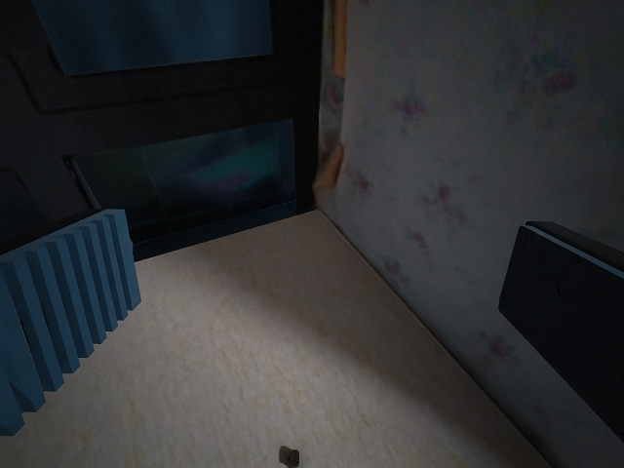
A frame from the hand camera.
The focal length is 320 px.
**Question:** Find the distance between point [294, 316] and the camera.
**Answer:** ~24.5 in

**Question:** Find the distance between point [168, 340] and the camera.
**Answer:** ~22.8 in

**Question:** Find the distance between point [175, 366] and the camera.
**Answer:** ~21.5 in

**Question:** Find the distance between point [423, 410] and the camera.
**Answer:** ~19.6 in

